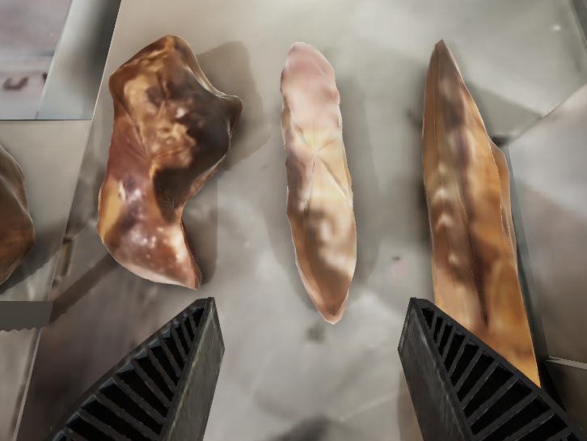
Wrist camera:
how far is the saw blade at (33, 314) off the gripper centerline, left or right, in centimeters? It comes to 16.6 cm to the left.
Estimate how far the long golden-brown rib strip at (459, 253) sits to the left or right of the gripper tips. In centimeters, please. 8.0 cm to the right, roughly.
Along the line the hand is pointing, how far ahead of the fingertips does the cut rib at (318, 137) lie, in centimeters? 11.6 cm in the pointing direction.
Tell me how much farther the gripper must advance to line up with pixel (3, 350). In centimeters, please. 3.7 cm or so.
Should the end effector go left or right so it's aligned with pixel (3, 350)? Left, judging by the image.
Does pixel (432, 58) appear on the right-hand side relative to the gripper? yes
